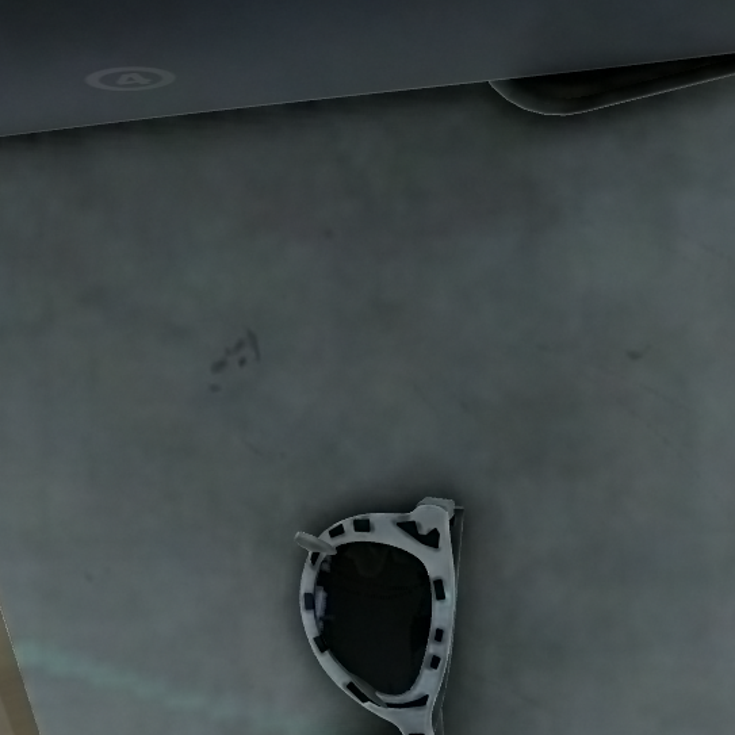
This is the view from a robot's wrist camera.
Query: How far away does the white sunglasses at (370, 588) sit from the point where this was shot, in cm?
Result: 17.0 centimeters
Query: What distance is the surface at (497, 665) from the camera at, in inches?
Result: 7.5 inches
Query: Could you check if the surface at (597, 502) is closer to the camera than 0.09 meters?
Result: no
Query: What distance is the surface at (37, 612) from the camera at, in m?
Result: 0.181 meters
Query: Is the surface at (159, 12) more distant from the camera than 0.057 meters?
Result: yes
